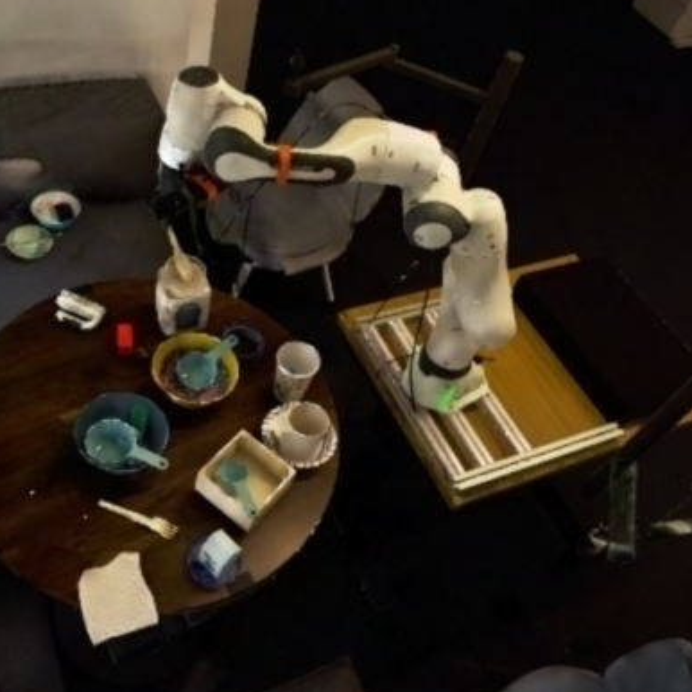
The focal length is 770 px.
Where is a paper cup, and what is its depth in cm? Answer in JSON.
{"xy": [298, 359], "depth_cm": 160.3}
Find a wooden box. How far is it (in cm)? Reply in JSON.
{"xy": [276, 479], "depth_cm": 150.2}
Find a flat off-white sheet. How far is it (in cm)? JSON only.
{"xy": [117, 583], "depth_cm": 132.9}
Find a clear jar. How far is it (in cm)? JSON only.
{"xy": [194, 296], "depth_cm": 160.7}
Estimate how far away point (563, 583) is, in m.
2.645
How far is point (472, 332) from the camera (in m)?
1.628
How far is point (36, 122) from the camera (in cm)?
257.1
